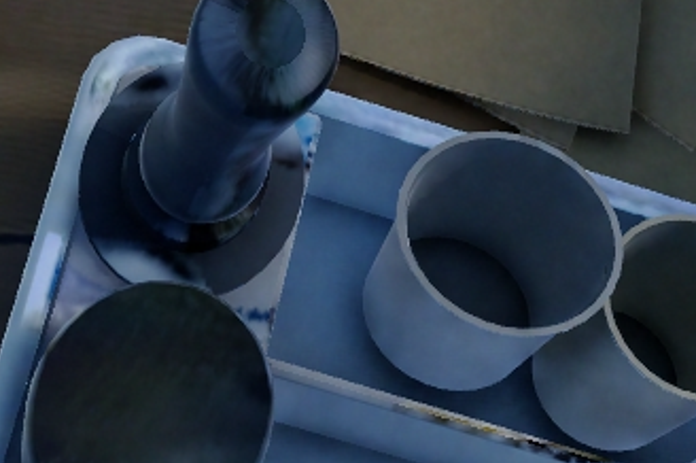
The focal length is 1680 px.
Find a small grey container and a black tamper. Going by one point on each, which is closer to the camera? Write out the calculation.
Small grey container: pixel (459, 319), depth ~ 43.0 cm
Black tamper: pixel (202, 132), depth ~ 38.2 cm
Comparison: 38.2 < 43.0
Closer: black tamper
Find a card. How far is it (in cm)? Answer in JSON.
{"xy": [694, 32], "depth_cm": 54.4}
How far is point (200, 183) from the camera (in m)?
0.405
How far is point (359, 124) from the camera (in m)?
0.454
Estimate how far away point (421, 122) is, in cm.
45.8
